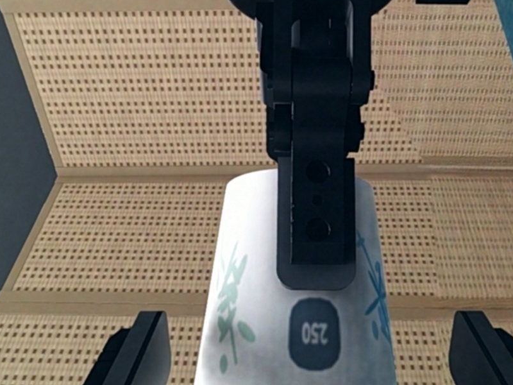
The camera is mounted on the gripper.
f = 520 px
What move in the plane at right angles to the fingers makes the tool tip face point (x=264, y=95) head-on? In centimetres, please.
1.4 centimeters left, 6.6 centimeters up
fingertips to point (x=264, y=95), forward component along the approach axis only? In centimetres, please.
2.9 centimeters
